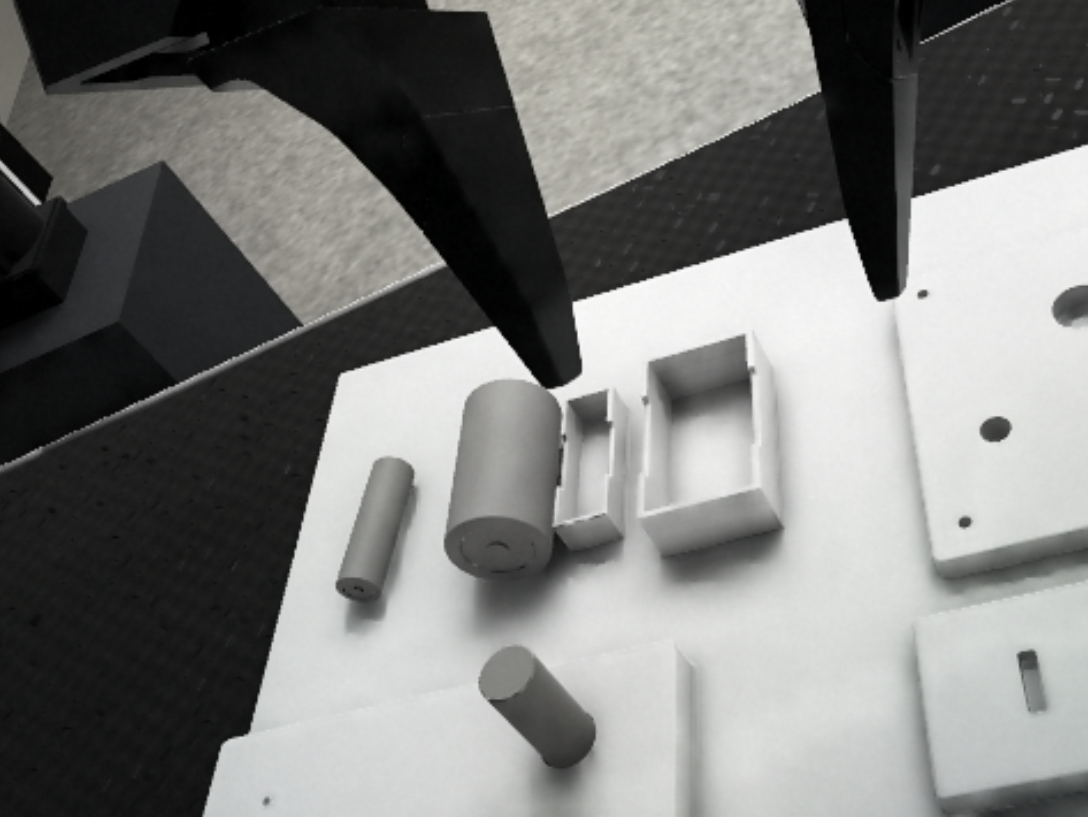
the large grey cylinder at pixel column 495, row 475 actual length:
6.5 cm.
width across the large grey cylinder at pixel column 495, row 475:
3.3 cm.
the thin grey rod depth value:
45.9 cm.
Distance (the grey peg at pixel column 553, row 705, the thin grey rod at pixel column 380, row 502):
13.8 cm.
